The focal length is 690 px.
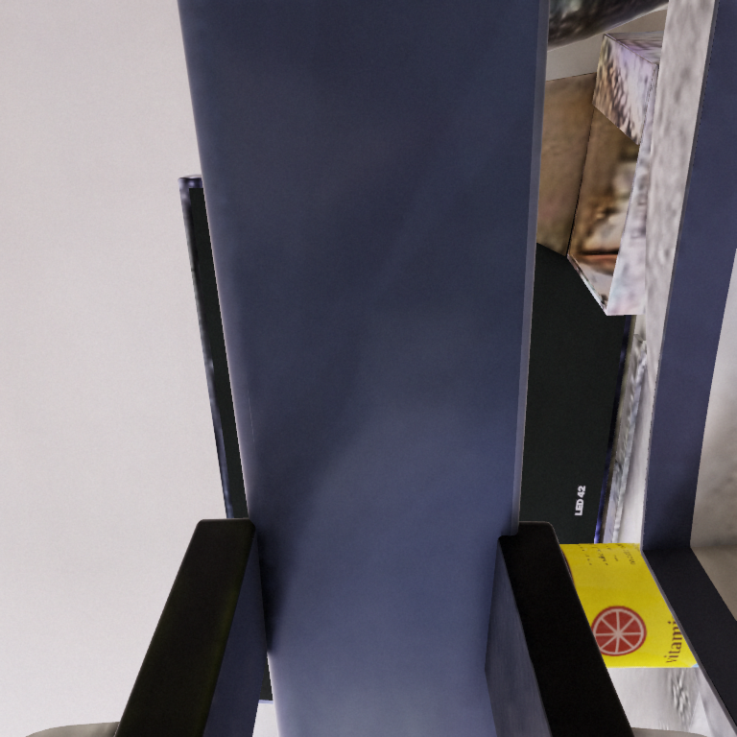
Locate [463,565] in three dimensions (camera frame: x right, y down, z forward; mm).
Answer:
(11, 23, 79)

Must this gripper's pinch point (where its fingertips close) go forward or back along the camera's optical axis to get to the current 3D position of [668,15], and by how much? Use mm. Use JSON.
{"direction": "forward", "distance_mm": 460}

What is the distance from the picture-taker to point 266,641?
0.09m

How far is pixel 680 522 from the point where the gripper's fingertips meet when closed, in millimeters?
268

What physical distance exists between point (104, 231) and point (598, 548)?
3.066 ft

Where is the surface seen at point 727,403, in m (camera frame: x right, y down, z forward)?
(0.152, 0.015, 0.291)

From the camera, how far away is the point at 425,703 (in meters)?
0.09

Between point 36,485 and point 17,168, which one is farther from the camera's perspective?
point 36,485

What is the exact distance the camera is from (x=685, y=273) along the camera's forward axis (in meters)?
0.27

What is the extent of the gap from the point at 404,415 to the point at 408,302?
0.48 inches

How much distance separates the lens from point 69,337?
3.891 ft

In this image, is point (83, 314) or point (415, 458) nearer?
point (415, 458)

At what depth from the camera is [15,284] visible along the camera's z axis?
1.15m

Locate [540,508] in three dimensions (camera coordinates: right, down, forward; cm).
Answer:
(25.5, 20.7, 101.7)

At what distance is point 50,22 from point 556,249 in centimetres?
78.8

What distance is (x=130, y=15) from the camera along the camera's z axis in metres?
0.99

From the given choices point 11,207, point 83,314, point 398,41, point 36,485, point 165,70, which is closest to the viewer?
point 398,41

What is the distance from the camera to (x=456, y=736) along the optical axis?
0.09m

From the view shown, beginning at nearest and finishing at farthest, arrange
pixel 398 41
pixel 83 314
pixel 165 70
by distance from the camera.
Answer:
pixel 398 41 → pixel 165 70 → pixel 83 314

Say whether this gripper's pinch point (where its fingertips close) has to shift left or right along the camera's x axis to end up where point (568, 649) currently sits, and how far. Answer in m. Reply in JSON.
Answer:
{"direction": "right", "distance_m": 0.018}

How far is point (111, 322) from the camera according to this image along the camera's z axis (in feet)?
3.85

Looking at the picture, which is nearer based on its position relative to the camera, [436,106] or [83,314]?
[436,106]

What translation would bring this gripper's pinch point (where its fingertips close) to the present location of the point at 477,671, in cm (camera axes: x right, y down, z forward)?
(1.3, 1.2, 0.0)

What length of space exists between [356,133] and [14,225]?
1.21 meters

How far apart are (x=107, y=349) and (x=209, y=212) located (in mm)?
1213

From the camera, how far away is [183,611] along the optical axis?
6.6cm
